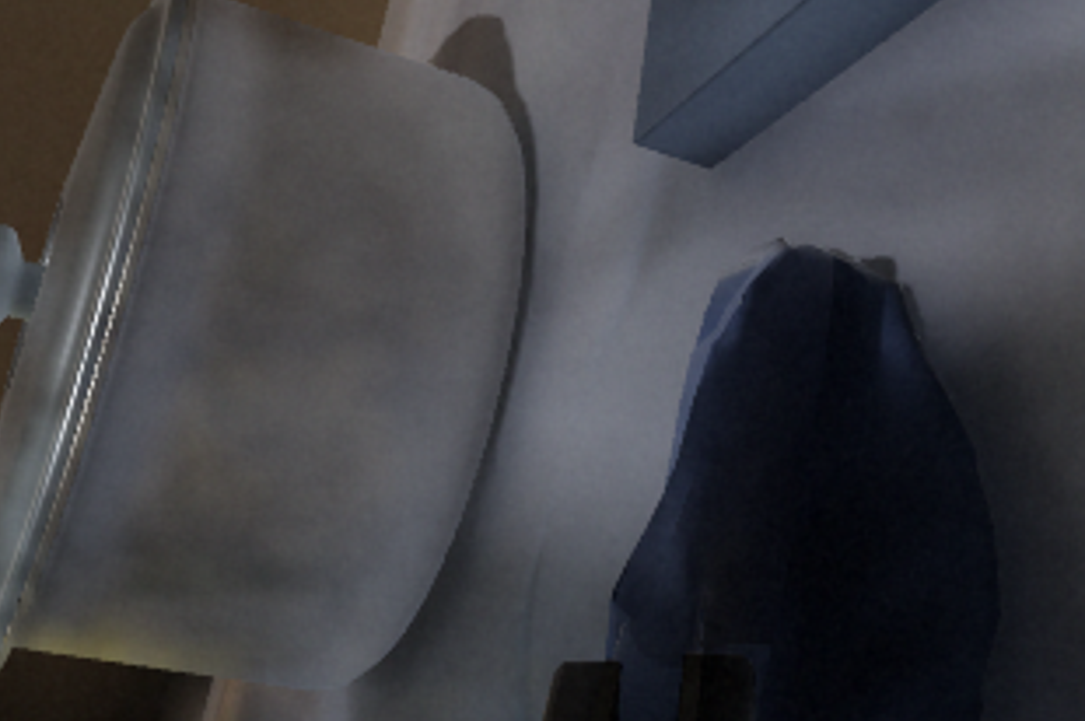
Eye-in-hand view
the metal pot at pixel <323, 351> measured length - 15cm
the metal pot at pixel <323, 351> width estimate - 8cm
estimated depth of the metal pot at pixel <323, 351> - 33cm
